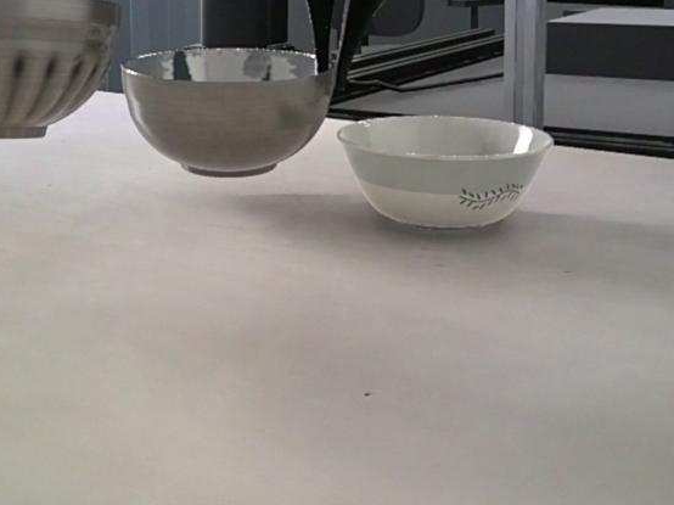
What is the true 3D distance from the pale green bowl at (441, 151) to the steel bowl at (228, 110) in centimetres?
16 centimetres
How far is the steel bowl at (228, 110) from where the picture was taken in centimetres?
64 centimetres
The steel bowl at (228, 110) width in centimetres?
13 centimetres
